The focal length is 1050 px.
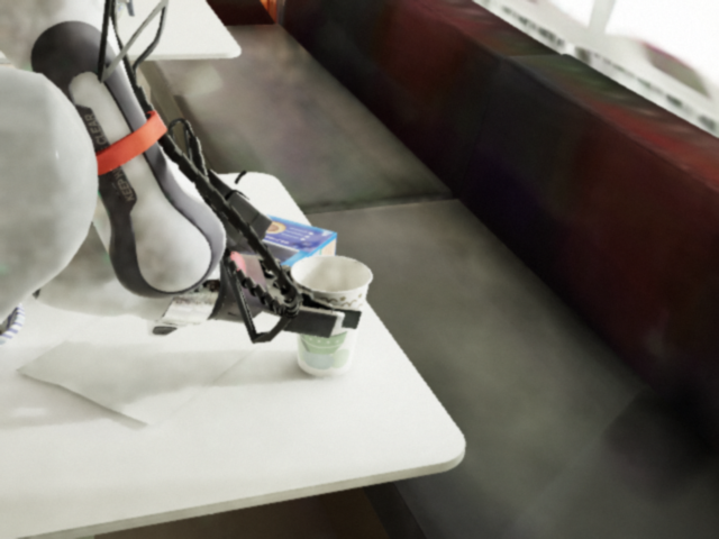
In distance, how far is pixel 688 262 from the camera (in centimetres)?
159.4

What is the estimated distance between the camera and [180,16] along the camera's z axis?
8.157 feet

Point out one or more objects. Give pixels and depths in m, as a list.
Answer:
- paper coffee cup (340,277): 1.179 m

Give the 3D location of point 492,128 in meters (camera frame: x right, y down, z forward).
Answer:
(0.273, -0.289, 2.147)

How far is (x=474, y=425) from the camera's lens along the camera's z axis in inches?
60.40

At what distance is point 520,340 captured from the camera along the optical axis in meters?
1.749

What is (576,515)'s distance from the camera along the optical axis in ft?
4.486

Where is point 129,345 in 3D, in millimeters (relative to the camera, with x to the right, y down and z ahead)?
(-261, 86, 1187)

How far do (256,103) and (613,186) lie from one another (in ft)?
3.978

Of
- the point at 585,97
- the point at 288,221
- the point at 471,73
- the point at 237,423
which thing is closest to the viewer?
the point at 237,423

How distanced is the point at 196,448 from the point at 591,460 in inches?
26.06

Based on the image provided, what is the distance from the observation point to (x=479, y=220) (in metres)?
2.166

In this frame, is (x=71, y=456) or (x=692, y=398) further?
(x=692, y=398)

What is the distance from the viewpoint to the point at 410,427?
3.573ft

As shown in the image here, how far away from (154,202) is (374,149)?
1655 millimetres

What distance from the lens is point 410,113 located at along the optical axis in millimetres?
2506

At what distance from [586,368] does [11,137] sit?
1368mm

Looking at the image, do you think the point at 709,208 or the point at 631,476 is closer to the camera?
the point at 631,476
